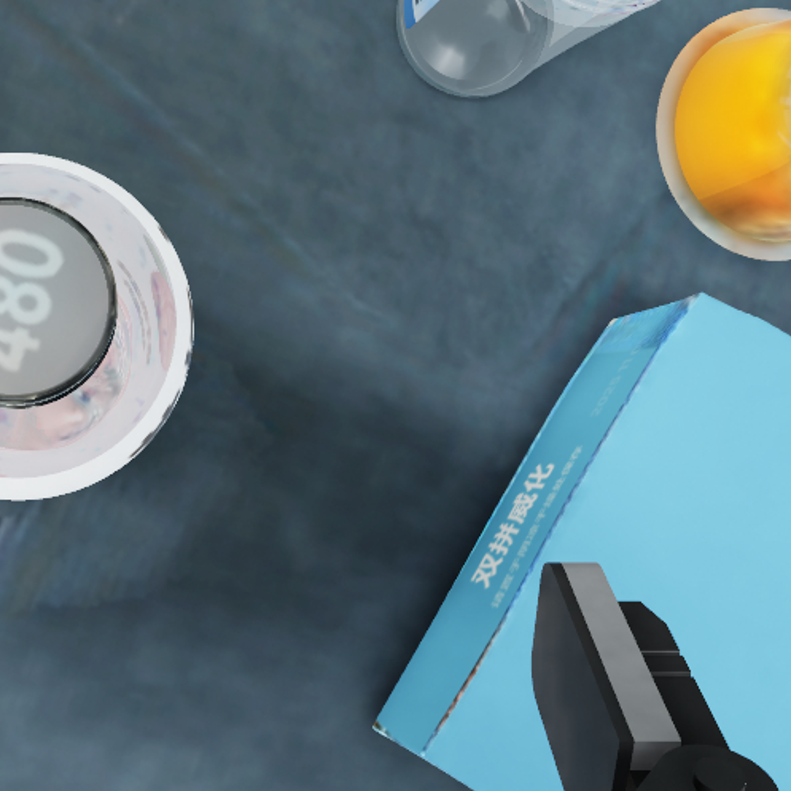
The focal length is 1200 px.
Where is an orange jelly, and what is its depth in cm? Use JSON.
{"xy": [764, 88], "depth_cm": 38.5}
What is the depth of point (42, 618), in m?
0.380
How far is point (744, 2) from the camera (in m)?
0.428
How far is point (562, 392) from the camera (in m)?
0.414
